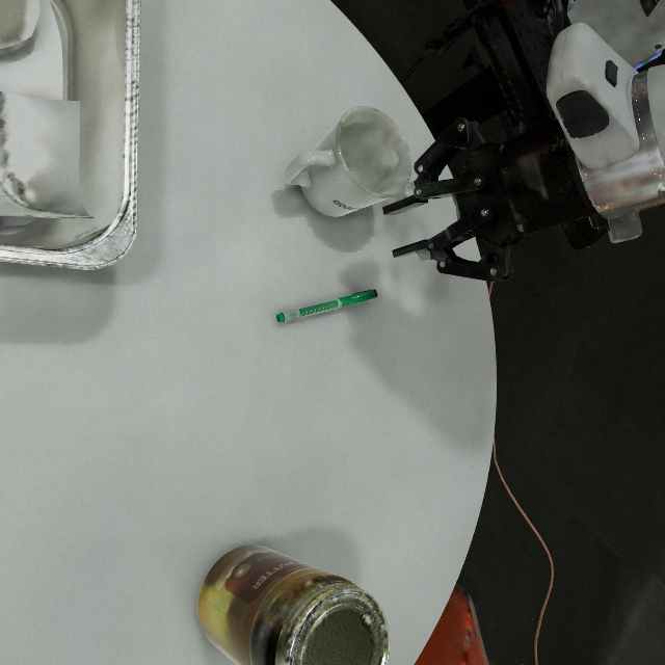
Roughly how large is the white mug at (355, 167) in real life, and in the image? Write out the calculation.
Real size ≈ 11.9 cm
Opposite edges: (311, 205), (400, 129)
Apparent size = √((400 − 311)² + (205 − 129)²) = 117 px
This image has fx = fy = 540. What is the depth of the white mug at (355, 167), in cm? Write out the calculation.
Distance = focal length × real size / apparent size = 540 × 11.9 / 117 = 54.9 cm
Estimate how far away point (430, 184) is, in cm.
46.2
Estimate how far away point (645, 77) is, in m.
0.34
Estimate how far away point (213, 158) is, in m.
0.53
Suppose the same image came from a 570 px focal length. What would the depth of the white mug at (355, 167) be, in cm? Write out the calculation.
Distance = focal length × real size / apparent size = 570 × 11.9 / 117 = 58.0 cm
